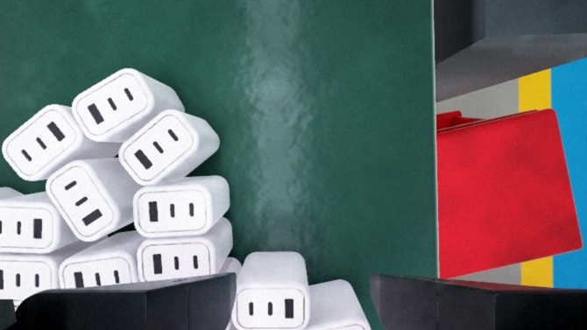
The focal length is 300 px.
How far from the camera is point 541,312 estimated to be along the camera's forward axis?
0.217 ft

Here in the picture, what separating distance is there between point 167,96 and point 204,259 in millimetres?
103

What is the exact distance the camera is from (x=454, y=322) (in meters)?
0.079

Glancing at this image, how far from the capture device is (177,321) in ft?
0.256

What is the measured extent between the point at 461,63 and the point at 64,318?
1.101 feet

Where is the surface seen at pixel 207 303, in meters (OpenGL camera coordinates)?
(-0.028, -0.045, -0.097)

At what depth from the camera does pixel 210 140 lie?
0.189 meters

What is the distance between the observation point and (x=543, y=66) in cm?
31.8

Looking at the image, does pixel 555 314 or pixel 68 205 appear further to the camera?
pixel 68 205

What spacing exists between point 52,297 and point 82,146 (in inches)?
5.09

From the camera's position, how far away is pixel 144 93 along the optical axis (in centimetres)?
16.2

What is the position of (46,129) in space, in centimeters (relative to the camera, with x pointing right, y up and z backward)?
(-13.7, 2.0, -16.2)

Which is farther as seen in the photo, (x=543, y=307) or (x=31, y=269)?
(x=31, y=269)

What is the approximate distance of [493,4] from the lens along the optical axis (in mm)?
215

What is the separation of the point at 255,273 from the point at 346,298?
62mm

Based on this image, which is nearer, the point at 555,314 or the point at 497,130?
the point at 555,314

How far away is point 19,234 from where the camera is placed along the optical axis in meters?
0.166
